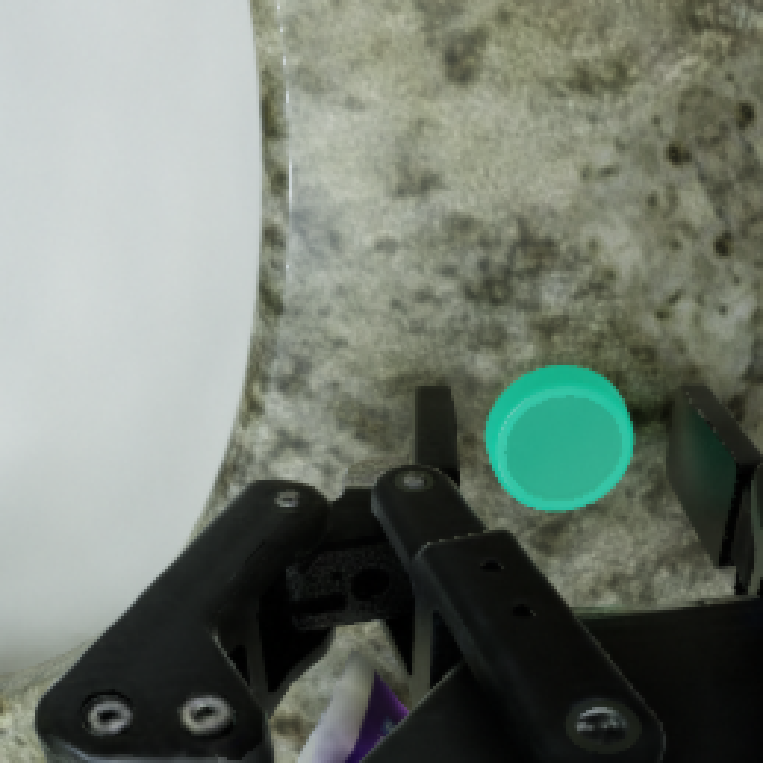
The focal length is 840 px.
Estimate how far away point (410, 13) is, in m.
0.154
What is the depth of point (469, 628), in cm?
8.4
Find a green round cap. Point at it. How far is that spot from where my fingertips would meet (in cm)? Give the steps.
Where the fingertips would meet: pixel (560, 421), depth ≈ 17.0 cm
Green round cap: pixel (552, 422), depth ≈ 16.5 cm
Ahead = object depth - fingertip depth = 16.5 - 17.0 = -0.5 cm
Right of the fingertips ≈ -0.3 cm
Down from the fingertips ≈ -0.1 cm
Distance = √(ahead² + right² + down²) = √((-0.5)² + (-0.3)² + (-0.1)²) = 0.6 cm
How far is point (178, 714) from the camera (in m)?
0.072
